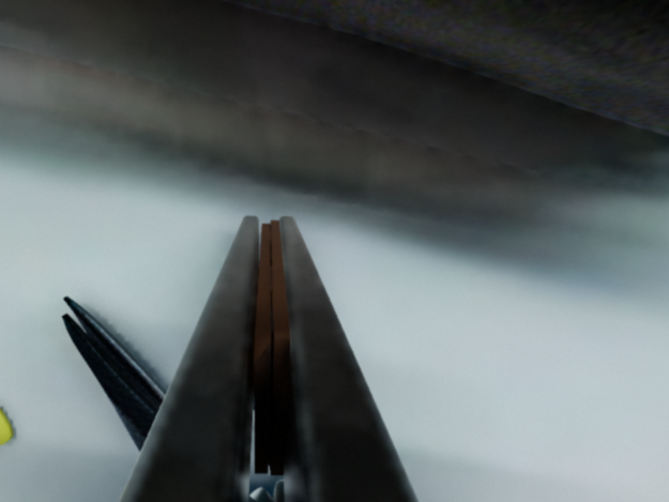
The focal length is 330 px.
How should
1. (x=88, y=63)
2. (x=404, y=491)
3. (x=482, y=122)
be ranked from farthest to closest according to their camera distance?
(x=482, y=122) > (x=88, y=63) > (x=404, y=491)

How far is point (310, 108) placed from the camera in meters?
0.089

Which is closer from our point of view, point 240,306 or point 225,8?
point 240,306

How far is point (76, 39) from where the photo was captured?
0.072 m

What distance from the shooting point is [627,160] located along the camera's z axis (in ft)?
0.369

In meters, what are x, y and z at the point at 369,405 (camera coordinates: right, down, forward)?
(0.002, 0.014, 0.030)

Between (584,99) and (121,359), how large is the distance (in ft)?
0.455

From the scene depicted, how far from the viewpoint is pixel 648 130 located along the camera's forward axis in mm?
113

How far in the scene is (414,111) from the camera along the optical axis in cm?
9.6

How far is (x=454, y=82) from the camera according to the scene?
0.098m

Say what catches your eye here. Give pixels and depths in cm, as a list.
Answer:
- green handled scissors [117, 368]: 8.1 cm

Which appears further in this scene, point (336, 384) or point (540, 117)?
point (540, 117)

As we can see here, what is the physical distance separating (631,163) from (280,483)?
0.139 m

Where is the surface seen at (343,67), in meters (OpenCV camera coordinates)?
(-0.001, -0.050, 0.090)

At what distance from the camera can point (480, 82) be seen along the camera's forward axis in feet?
0.326

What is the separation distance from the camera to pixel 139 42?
7.6 cm

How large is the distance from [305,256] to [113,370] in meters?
0.068

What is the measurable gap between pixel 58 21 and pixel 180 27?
32mm
